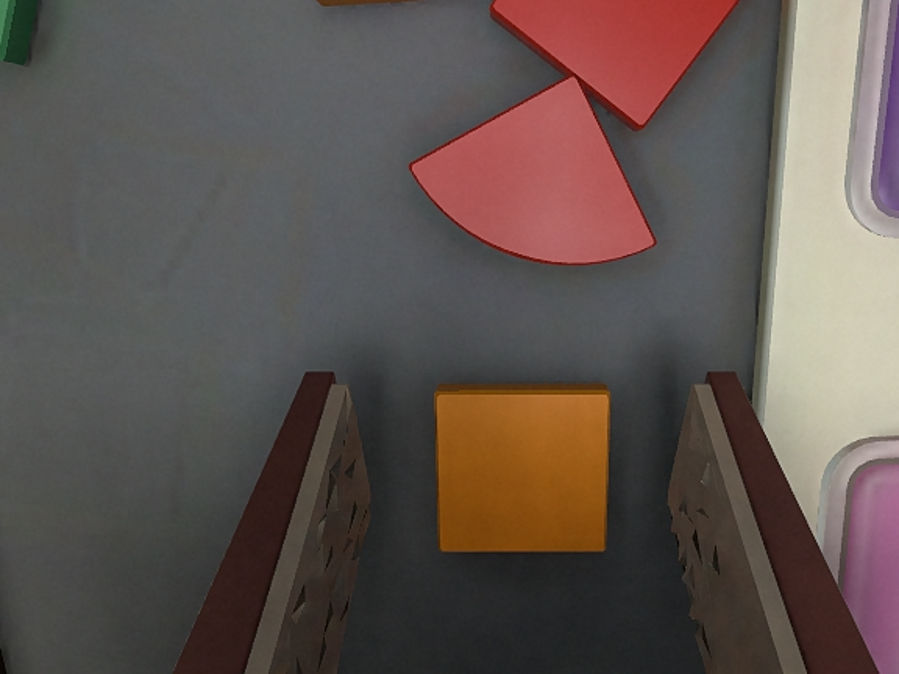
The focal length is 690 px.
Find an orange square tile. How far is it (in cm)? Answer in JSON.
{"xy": [554, 440], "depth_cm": 10.3}
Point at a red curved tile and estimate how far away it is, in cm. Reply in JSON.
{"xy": [570, 172], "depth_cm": 9.5}
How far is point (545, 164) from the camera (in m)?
0.095
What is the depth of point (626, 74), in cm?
9.2
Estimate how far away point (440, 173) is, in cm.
9.5
